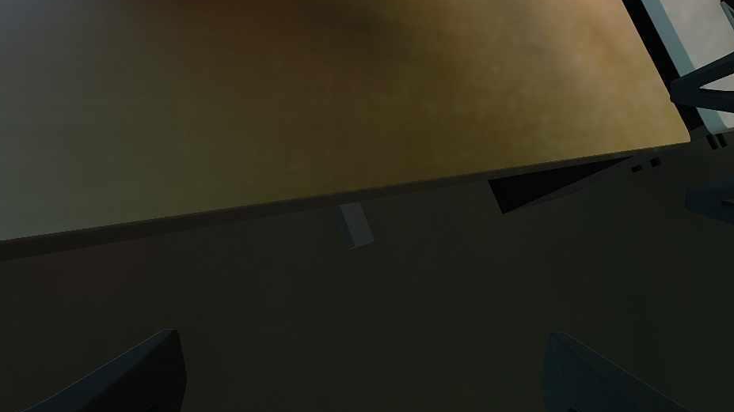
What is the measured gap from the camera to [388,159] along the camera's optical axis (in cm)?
36.5

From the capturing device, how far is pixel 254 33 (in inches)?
12.87

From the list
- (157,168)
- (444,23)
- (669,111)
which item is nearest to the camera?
(157,168)

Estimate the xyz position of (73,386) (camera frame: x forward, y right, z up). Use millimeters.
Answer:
(82, -44, -27)

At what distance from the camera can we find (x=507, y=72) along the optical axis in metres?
0.541

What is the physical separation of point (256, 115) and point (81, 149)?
0.098 m

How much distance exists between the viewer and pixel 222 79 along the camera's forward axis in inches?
11.70

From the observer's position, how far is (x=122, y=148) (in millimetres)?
243

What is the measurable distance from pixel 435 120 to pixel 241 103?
173 millimetres

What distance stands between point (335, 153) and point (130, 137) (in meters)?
0.123

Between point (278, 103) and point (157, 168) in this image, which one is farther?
point (278, 103)

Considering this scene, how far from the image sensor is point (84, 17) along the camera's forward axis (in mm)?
256

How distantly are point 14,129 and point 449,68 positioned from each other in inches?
13.32

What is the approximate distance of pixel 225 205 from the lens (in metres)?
0.268

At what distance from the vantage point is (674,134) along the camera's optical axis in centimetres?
85.1

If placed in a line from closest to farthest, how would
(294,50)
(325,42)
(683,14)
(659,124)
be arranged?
(294,50) < (325,42) < (659,124) < (683,14)

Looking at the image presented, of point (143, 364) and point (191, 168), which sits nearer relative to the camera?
point (143, 364)

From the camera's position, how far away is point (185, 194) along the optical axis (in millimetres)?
255

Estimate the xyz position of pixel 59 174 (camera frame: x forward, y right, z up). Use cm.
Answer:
(22.1, -12.5, 1.3)

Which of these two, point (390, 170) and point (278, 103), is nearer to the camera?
point (278, 103)

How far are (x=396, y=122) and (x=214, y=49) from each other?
0.452ft

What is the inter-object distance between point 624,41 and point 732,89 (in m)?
0.694

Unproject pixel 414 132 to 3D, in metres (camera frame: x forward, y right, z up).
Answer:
(0.397, 0.034, 0.053)
